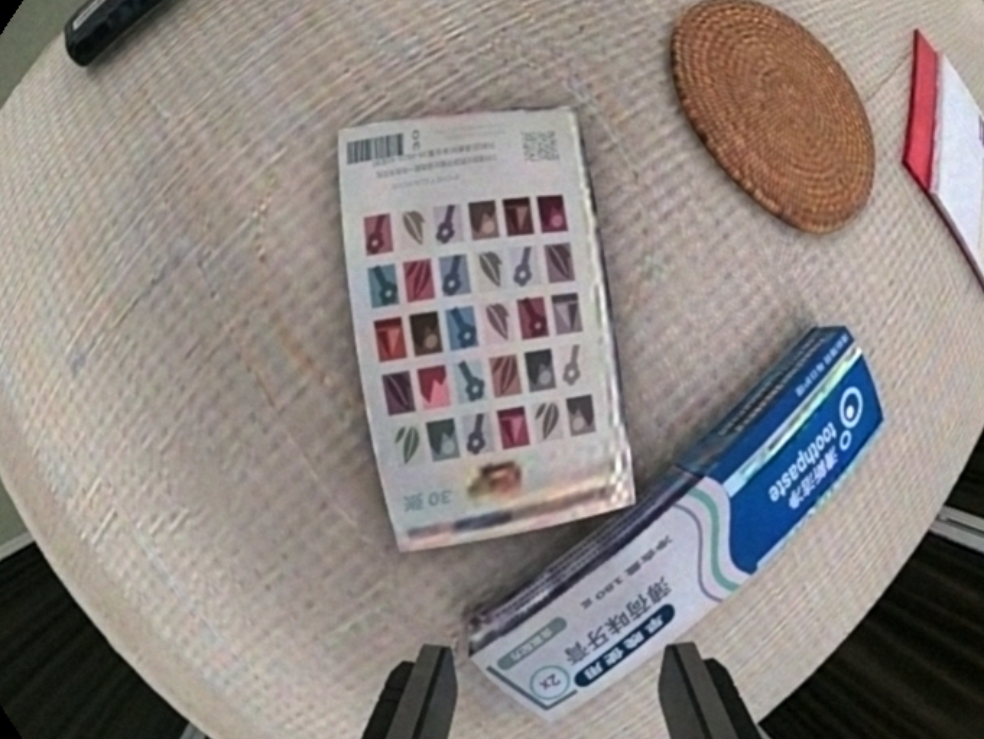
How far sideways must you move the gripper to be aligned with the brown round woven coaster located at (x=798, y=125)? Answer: 13.8 centimetres to the right
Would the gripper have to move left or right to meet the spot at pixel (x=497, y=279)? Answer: left
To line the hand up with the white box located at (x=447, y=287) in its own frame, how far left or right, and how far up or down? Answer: 3.9 centimetres to the left / 10.2 centimetres up
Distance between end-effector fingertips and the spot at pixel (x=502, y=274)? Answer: 13.3 centimetres
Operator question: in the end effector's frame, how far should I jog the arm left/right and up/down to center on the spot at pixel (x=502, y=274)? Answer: 2.0 centimetres to the left / 10.6 centimetres up
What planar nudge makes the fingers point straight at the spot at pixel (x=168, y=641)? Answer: 21.6 centimetres to the left / 7.9 centimetres down
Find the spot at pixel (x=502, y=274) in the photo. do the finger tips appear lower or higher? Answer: lower
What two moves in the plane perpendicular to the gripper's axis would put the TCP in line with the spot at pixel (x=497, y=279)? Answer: 2.1 centimetres to the left / 10.4 centimetres up
